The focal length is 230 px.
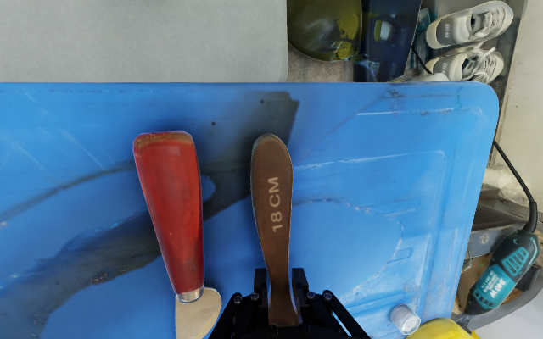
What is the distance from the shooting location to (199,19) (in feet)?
1.181

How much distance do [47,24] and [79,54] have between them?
48 millimetres

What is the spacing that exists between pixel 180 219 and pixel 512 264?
59.6cm

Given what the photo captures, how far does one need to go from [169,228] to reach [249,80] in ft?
1.100

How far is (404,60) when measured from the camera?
2.258ft

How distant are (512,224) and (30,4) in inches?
35.25

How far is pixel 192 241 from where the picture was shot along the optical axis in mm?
134

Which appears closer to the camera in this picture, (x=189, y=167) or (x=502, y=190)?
(x=189, y=167)

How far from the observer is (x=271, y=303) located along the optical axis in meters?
0.160

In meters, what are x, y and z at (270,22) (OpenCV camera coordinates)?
(-0.002, -0.249, 0.388)

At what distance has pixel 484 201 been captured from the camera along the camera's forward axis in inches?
28.67

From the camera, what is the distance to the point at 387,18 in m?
0.645

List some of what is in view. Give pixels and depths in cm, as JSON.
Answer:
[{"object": "sneaker", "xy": [465, 27], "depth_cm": 60.9}, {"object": "small white cap", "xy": [407, 323], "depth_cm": 23.3}, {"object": "red handled knife", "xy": [174, 156], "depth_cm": 11.6}, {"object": "dark wooden shoe brush", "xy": [275, 189], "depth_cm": 13.9}]

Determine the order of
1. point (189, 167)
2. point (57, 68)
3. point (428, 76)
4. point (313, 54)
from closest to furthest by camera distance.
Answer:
point (189, 167), point (57, 68), point (428, 76), point (313, 54)

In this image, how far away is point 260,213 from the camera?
143 millimetres

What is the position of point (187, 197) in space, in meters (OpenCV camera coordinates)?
(-0.045, 0.015, 0.125)

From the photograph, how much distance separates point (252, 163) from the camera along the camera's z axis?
13.5 centimetres

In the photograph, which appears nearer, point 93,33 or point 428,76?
point 93,33
